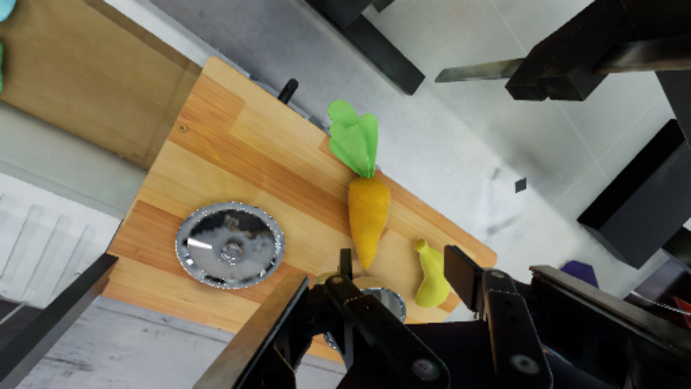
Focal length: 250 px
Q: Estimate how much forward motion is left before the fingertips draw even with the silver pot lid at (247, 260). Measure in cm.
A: It's 8.4 cm.
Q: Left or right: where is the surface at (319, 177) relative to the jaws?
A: My answer: left.
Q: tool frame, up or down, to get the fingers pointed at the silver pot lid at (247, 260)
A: It's down.
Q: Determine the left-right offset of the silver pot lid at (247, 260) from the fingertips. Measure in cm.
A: Something like 13.2 cm left.
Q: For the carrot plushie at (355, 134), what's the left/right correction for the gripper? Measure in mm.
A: About 24 mm left.
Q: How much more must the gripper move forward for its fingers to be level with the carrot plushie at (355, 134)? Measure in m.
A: Looks like 0.070 m.
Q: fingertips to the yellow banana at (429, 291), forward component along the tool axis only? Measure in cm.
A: Roughly 11.8 cm.
